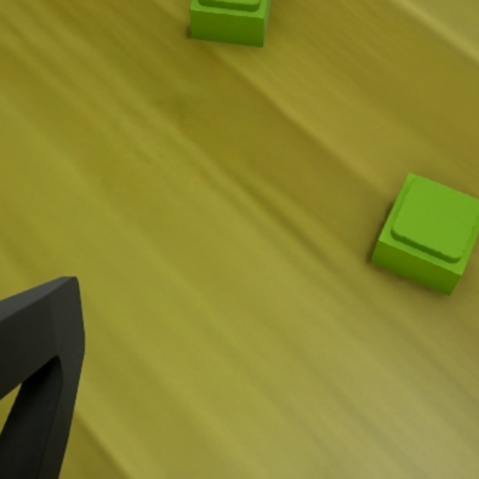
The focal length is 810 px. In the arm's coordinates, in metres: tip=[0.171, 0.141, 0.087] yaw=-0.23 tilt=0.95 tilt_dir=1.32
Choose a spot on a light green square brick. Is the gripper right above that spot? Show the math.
Light green square brick: at (442, 240)
Going straight down, the gripper lands at: (272, 476)
Error right in the image ≈ 0.058 m
Error up in the image ≈ 0.075 m
Image right, in the arm's axes = (cos(yaw), sin(yaw)) = (cos(-0.23), sin(-0.23)) = (0.974, -0.228)
Image up, in the arm's axes = (-sin(yaw), cos(yaw)) = (0.228, 0.974)
Move = error right × image right + error up × image up = 0.058 × (0.974, -0.228) + 0.075 × (0.228, 0.974) = (0.074, 0.060) m
Goal = tip + move = (0.171, 0.141) + (0.074, 0.060) = (0.245, 0.201) m
Length of the move = √(0.074² + 0.060²) = 0.095 m
Lined up (within 0.02 m)? 0.095 ≥ 0.02, so no
